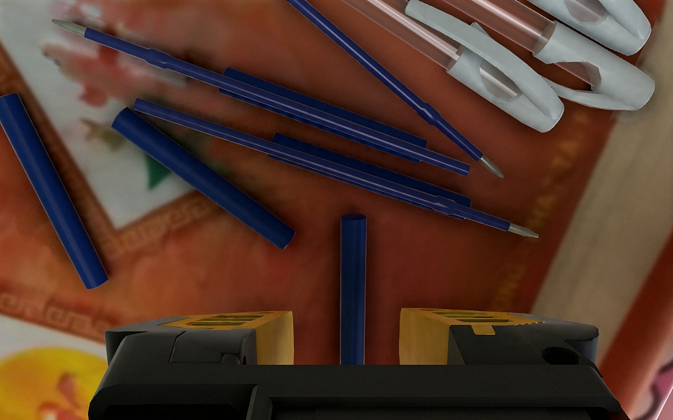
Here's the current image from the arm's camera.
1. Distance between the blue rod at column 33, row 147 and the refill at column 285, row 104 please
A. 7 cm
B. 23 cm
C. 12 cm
A
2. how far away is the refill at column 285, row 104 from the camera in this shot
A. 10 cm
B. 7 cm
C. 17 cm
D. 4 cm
C
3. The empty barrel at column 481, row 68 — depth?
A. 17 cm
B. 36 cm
A
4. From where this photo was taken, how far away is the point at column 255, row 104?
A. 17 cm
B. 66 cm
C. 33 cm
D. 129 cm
A
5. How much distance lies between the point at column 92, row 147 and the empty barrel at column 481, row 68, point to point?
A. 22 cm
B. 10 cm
B
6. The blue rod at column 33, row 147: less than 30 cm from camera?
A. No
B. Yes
B
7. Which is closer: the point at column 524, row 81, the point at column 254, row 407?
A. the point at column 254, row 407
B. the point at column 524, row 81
A
